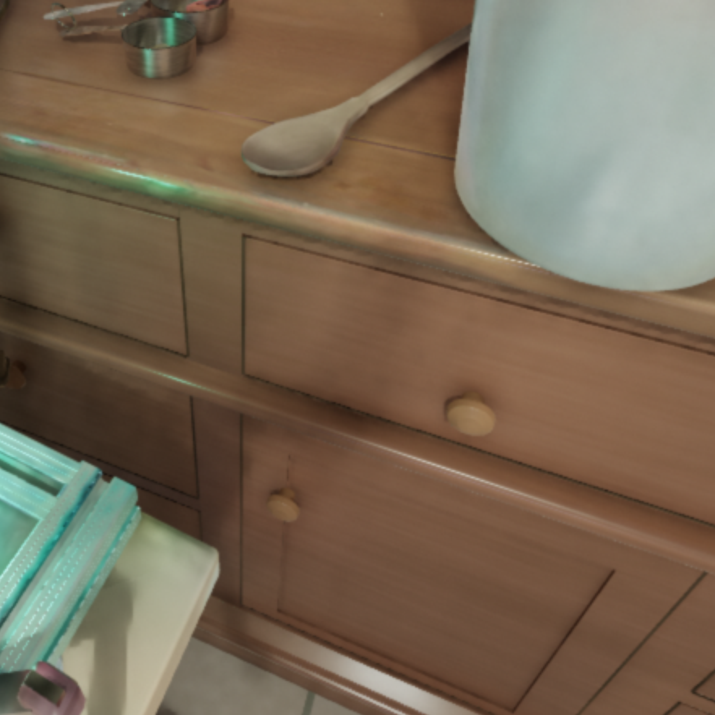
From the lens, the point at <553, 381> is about 56.3 cm away.
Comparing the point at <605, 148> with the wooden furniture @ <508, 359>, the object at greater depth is the wooden furniture @ <508, 359>.
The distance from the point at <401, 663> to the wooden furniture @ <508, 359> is 60.0 cm.
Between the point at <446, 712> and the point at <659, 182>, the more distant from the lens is the point at <446, 712>.
